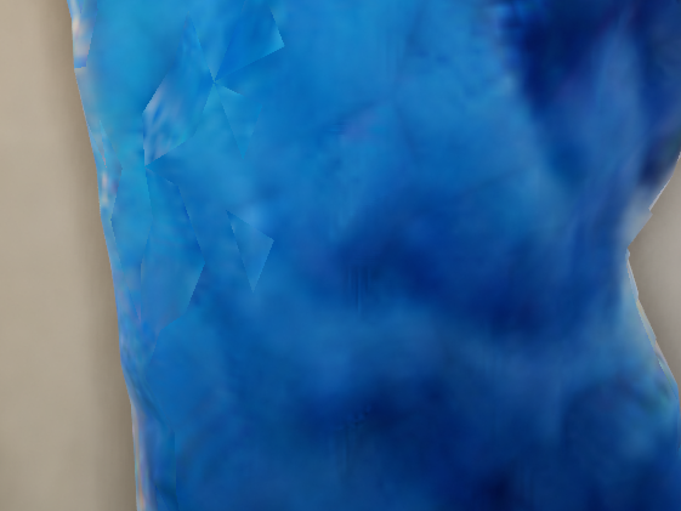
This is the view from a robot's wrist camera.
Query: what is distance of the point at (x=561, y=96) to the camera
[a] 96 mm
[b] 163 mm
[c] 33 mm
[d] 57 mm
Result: [a] 96 mm
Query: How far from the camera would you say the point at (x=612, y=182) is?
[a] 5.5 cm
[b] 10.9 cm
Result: [b] 10.9 cm
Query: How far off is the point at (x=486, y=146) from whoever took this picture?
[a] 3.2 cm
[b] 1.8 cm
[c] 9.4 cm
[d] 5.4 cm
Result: [c] 9.4 cm
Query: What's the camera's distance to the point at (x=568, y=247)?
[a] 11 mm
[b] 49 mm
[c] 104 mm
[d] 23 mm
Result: [c] 104 mm
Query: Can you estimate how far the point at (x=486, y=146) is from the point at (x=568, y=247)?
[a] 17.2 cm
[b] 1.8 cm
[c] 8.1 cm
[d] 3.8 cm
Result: [b] 1.8 cm
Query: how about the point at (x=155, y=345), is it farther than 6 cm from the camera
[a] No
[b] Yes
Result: [b] Yes
